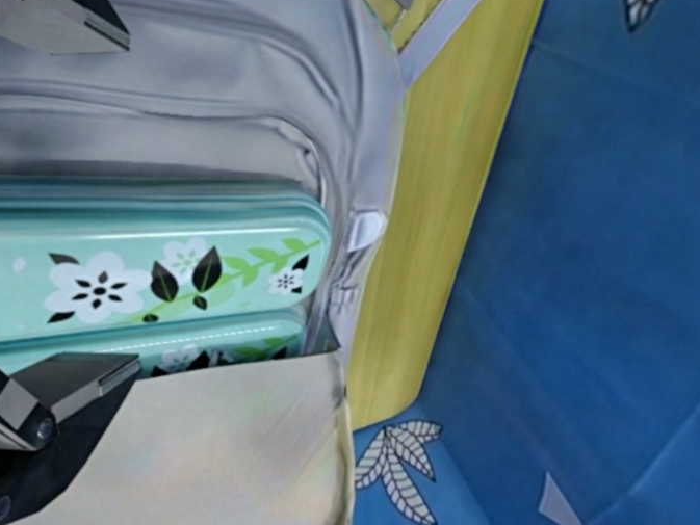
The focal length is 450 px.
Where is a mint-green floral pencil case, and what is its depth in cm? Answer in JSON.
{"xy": [30, 255], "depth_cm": 18.9}
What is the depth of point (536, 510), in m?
0.408
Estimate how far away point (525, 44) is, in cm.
31.9
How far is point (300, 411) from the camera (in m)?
0.263
